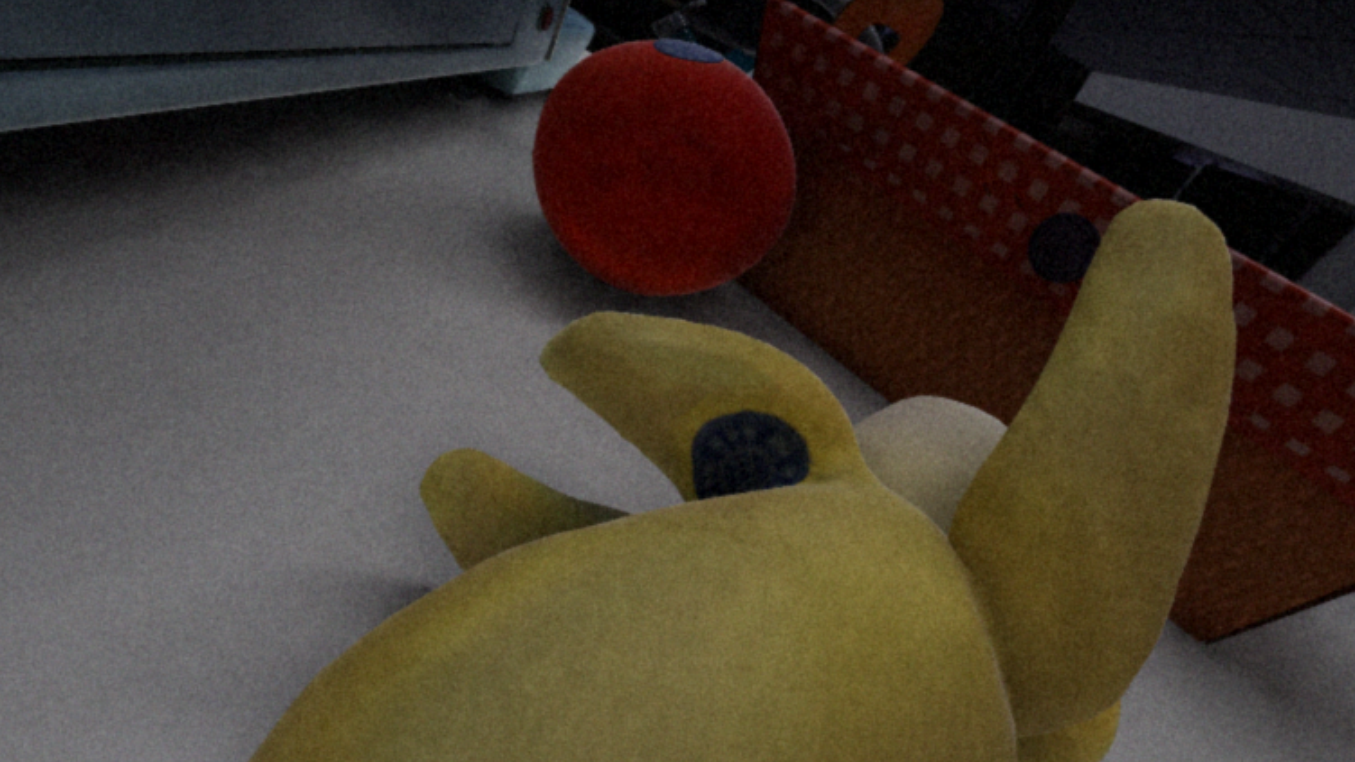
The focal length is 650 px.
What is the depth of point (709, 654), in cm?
4.7
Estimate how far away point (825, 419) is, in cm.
8.6
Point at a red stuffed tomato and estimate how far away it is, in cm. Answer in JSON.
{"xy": [706, 154], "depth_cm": 17.6}
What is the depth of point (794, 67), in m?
0.225
